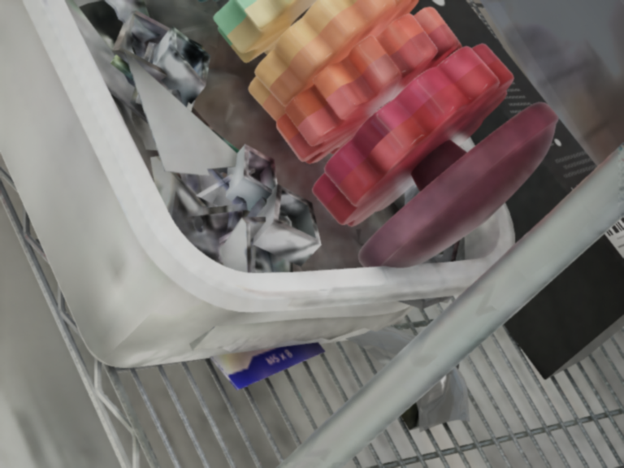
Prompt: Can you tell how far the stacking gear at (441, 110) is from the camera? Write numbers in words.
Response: Thirty-eight inches

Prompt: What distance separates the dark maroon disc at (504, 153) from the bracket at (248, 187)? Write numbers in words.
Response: Six inches

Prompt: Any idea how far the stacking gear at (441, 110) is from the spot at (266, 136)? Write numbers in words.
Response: Seven inches

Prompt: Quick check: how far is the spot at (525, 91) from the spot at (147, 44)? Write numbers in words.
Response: Fifteen inches

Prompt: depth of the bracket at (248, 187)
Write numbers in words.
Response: Thirty-eight inches

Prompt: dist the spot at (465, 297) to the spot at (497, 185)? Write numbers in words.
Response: Seven inches

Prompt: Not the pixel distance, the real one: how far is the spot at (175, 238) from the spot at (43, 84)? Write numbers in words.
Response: Six inches

